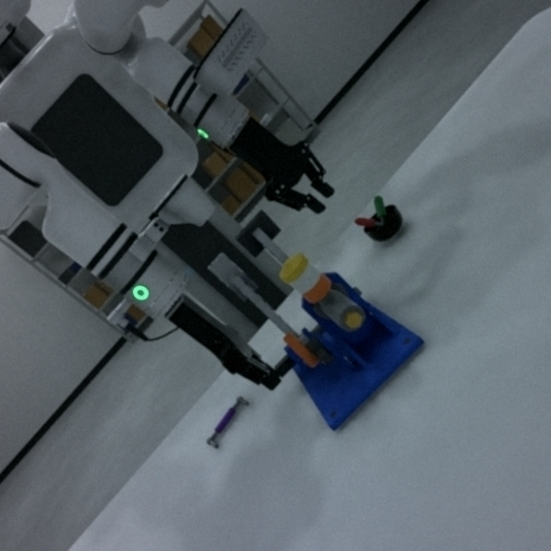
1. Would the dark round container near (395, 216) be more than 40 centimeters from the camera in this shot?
Yes
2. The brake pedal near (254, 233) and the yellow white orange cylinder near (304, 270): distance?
The brake pedal near (254, 233) and the yellow white orange cylinder near (304, 270) sit about 11.6 centimeters from each other.
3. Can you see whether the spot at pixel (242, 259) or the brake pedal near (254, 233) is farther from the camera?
From the camera's viewpoint, the farther of the spot at pixel (242, 259) and the brake pedal near (254, 233) is the spot at pixel (242, 259).
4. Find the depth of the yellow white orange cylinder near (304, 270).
The scene depth at the yellow white orange cylinder near (304, 270) is 41.7 centimeters.
